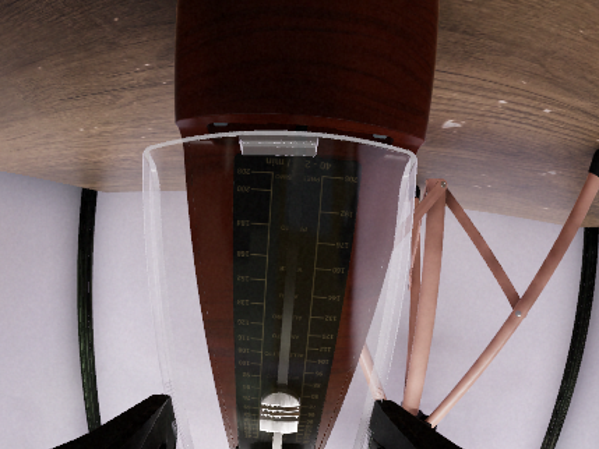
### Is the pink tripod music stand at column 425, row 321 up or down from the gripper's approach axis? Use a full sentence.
To aim directly at the pink tripod music stand at column 425, row 321, the end effector must shift, in its own frame, down.

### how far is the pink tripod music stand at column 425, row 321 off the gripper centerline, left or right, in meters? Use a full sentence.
For the fingers to line up with the pink tripod music stand at column 425, row 321, the hand should shift 0.141 meters right.

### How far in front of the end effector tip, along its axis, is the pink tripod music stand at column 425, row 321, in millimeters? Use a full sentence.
In the gripper's forward direction, the gap from the tips to the pink tripod music stand at column 425, row 321 measures 206 millimeters.

